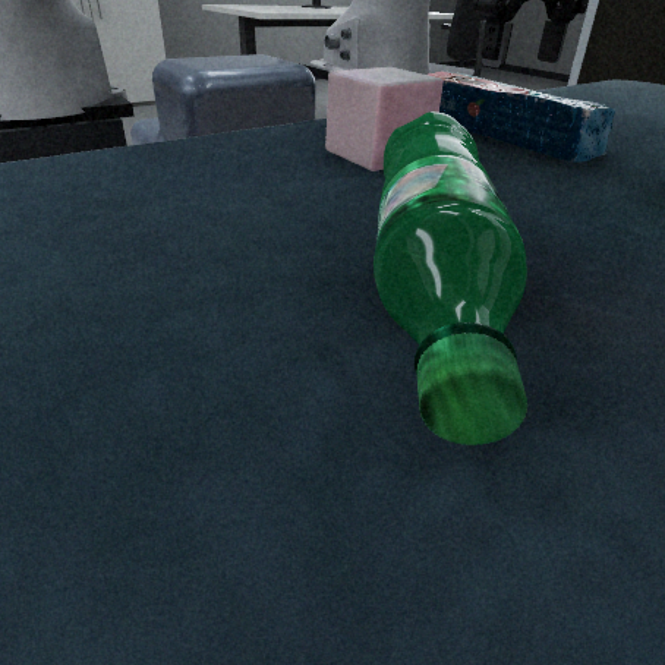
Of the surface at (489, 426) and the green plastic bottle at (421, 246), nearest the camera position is the surface at (489, 426).
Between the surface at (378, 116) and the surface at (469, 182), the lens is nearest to the surface at (469, 182).
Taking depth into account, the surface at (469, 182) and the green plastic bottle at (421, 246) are 50 mm apart.
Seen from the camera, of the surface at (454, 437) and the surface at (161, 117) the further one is the surface at (161, 117).
